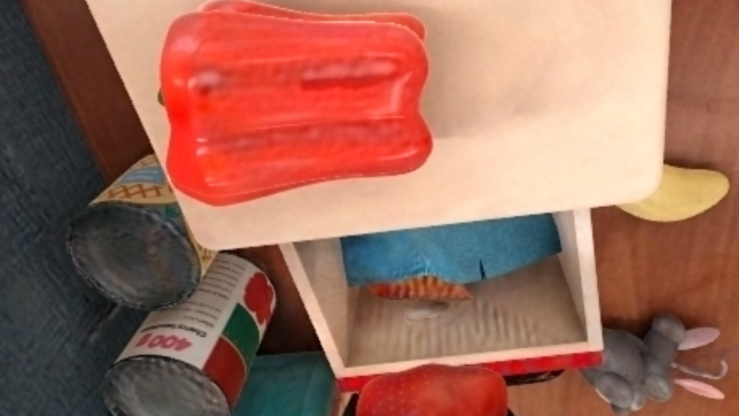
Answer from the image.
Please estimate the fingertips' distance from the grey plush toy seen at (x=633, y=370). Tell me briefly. Roughly 7.2 inches.
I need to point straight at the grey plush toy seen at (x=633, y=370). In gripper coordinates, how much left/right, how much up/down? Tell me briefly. Move 4.9 inches right and 1.9 inches down.
